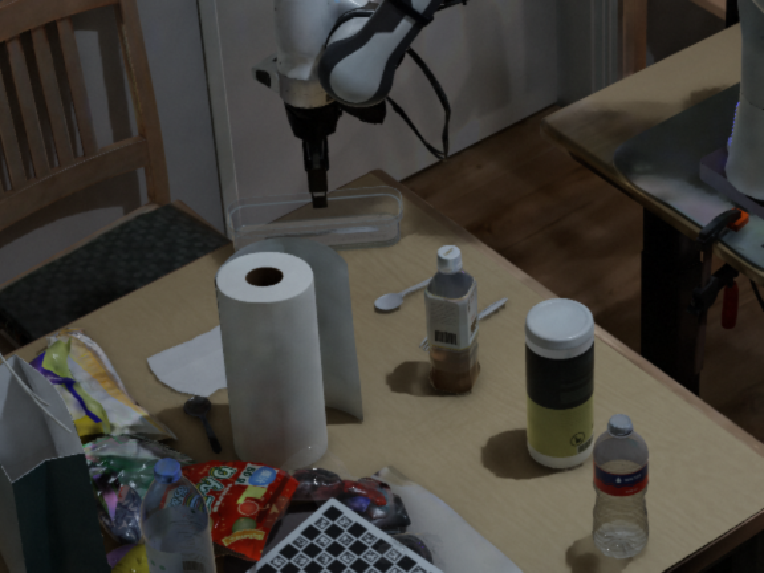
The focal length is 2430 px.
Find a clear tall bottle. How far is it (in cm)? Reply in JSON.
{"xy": [183, 548], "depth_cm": 279.3}
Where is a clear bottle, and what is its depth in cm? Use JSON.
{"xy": [446, 352], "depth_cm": 317.3}
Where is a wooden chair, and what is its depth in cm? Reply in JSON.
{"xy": [33, 20], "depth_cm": 390.5}
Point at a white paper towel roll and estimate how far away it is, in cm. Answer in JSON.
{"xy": [273, 336], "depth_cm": 299.1}
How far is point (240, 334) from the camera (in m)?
3.001
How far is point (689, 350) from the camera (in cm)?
369.8
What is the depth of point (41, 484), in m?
2.803
